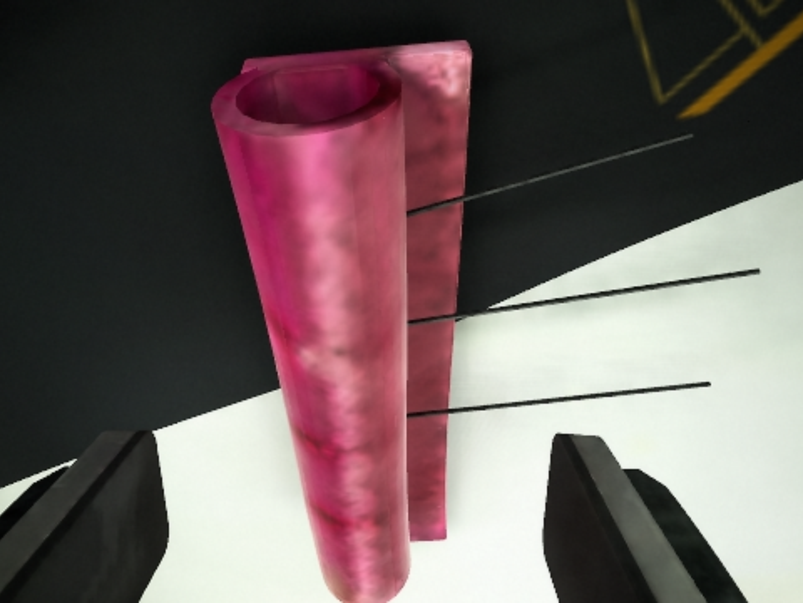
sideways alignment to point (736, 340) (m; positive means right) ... 0.09
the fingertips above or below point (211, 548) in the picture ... above
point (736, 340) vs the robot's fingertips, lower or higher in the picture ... higher
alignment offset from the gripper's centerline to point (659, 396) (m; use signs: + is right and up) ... 0.08, -0.02
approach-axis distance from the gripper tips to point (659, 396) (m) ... 0.07
